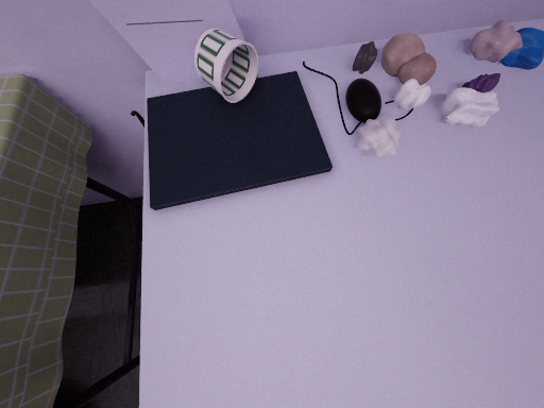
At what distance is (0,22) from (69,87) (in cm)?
12.5

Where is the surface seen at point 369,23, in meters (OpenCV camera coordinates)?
(0.216, -0.401, 0.433)

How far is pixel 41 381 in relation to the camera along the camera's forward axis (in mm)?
332

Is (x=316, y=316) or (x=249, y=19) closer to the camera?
(x=316, y=316)

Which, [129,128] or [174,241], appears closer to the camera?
[174,241]

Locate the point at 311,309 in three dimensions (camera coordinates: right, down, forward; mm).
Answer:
(56, 150, 276)

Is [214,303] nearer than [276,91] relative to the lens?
Yes

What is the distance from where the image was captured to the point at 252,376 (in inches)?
9.87

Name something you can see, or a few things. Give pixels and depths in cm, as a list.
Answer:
- mouse (360, 99): 35.8 cm
- laptop (211, 153): 33.9 cm

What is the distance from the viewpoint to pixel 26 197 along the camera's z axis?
1.194ft

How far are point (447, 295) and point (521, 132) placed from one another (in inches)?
14.36

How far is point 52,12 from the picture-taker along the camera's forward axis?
0.333 metres

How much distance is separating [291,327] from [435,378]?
0.192 metres

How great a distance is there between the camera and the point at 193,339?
0.264 meters

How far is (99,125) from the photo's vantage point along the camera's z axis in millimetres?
565

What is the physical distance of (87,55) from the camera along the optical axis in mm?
400

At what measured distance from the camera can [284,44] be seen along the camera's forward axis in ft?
1.452

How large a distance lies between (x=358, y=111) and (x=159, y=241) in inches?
16.32
